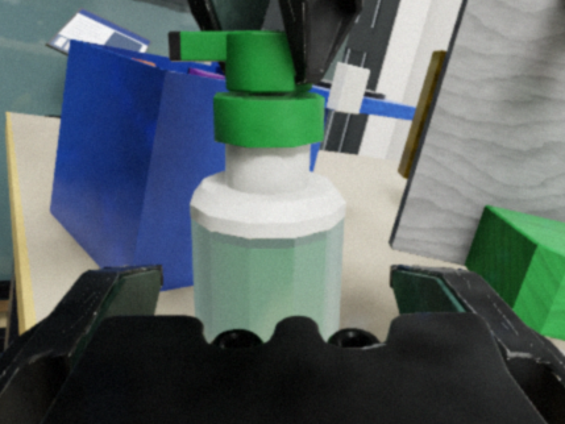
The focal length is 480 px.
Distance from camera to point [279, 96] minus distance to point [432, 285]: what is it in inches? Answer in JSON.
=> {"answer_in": 0.8}
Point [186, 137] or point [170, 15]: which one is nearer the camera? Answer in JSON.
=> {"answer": "point [186, 137]"}
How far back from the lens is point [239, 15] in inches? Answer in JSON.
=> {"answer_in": 4.7}
